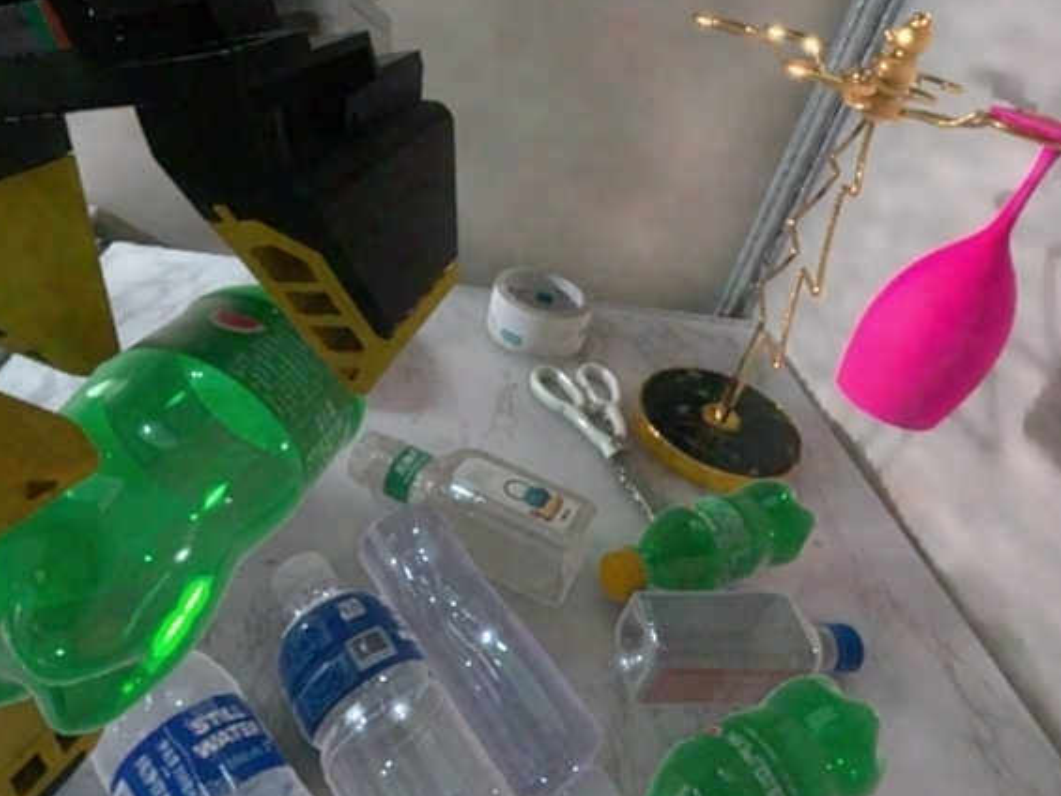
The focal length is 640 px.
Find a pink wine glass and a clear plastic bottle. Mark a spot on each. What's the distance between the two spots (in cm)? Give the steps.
Pink wine glass: at (892, 378), depth ≈ 37.4 cm
Clear plastic bottle: at (476, 485), depth ≈ 39.0 cm
Offset in the image plane ≈ 25.5 cm
Depth offset = 39.0 - 37.4 = 1.6 cm
Distance = √(offset in the image plane² + depth offset²) = √(25.5² + 1.6²) = 25.6 cm
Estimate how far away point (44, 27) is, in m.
0.09
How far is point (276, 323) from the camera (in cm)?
17.5
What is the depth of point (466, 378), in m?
0.57
